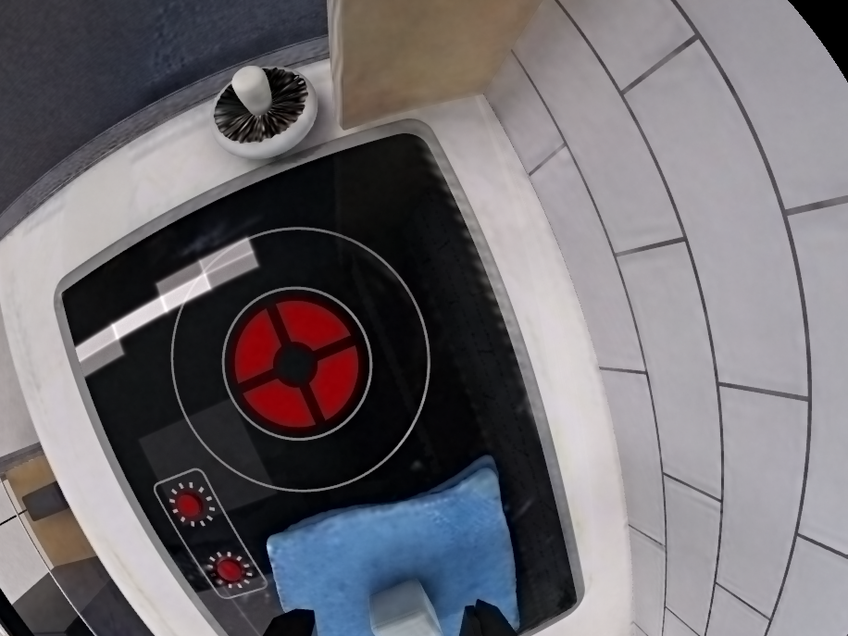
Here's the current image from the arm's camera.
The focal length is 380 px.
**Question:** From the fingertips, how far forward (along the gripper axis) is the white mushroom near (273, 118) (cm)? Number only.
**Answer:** 5.4

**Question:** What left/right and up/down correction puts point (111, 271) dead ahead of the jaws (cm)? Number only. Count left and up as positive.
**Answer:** 12.1, 11.6

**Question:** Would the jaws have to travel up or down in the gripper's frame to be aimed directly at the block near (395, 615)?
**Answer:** down

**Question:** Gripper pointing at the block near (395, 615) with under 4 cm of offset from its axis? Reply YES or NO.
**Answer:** YES

